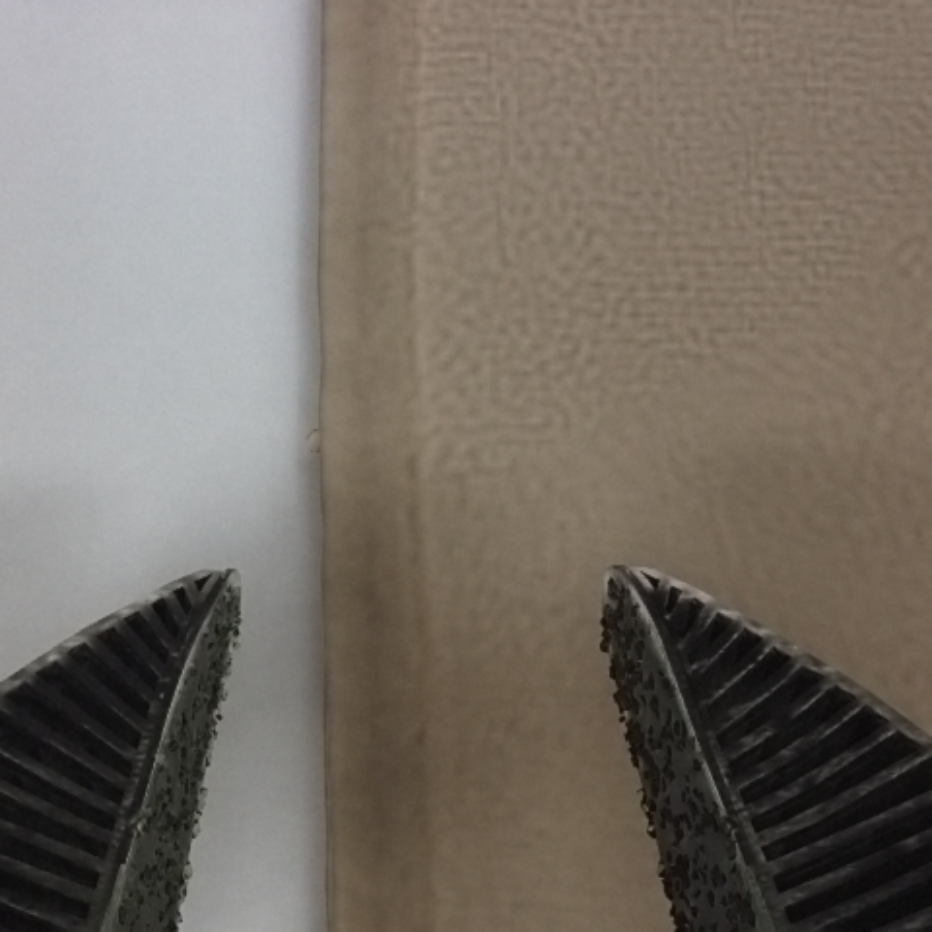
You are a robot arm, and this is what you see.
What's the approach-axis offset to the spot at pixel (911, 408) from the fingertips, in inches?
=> 1.6
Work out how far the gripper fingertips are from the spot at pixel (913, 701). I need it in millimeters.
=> 77
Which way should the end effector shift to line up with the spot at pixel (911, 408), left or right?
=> right
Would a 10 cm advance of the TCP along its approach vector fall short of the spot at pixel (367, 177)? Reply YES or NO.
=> NO.
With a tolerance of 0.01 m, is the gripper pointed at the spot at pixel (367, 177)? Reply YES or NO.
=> NO.
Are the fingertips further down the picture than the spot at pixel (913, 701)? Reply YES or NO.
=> NO.
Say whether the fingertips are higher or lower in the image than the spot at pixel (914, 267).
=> Lower.
